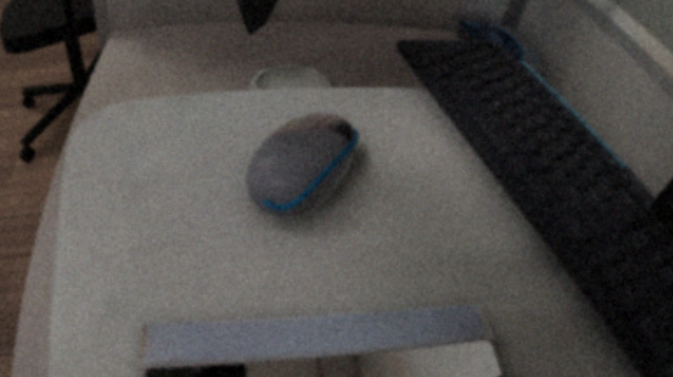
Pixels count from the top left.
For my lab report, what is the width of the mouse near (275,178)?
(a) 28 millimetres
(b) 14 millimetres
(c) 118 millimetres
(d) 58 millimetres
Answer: (d) 58 millimetres
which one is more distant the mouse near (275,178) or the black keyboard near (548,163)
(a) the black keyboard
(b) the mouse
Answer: (a) the black keyboard
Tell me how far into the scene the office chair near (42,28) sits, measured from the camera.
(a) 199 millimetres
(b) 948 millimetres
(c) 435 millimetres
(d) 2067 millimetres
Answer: (b) 948 millimetres
